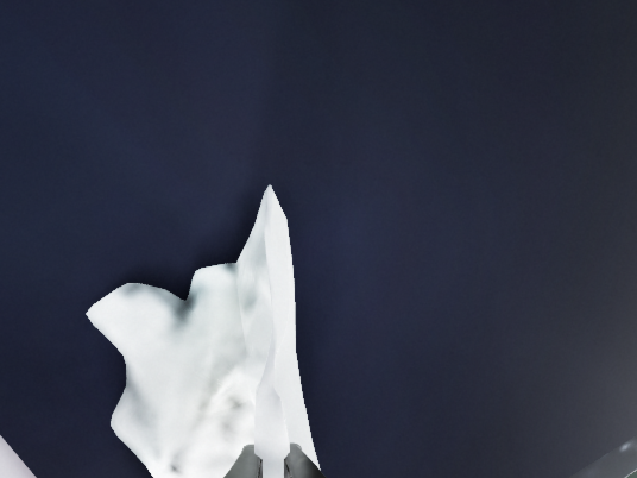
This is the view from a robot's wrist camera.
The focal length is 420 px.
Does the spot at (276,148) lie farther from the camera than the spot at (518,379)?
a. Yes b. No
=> b
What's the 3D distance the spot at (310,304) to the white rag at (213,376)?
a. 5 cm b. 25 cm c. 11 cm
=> a
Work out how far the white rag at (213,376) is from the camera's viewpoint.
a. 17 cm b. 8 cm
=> a
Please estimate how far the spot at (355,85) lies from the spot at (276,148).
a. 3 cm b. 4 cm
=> b
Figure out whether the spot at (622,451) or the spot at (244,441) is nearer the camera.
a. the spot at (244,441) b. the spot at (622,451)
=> a
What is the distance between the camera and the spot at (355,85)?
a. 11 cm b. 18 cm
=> b
